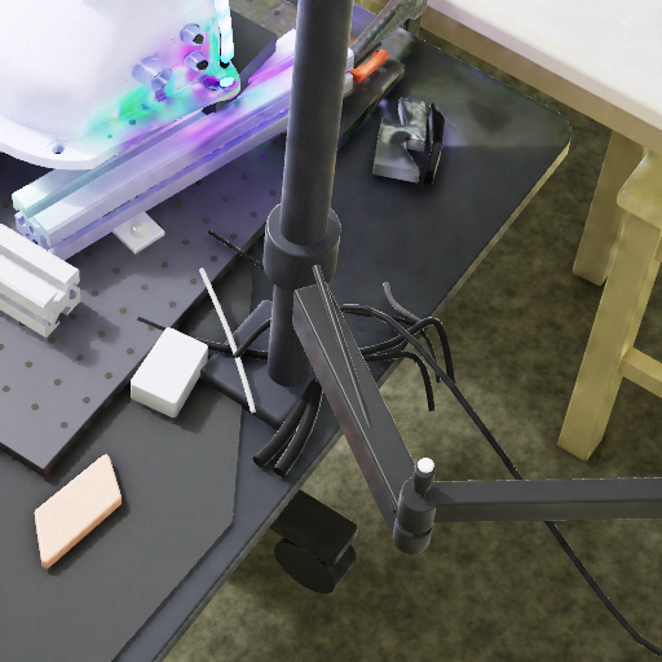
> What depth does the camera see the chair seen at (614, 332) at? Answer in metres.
2.16 m.
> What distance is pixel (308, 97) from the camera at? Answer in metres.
1.25 m.
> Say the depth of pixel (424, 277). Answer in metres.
1.58 m.
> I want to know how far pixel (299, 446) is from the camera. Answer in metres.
1.48 m.
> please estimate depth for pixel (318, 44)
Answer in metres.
1.21 m.
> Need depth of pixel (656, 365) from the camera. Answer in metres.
2.19 m.
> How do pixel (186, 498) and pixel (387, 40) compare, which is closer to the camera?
Pixel (186, 498).
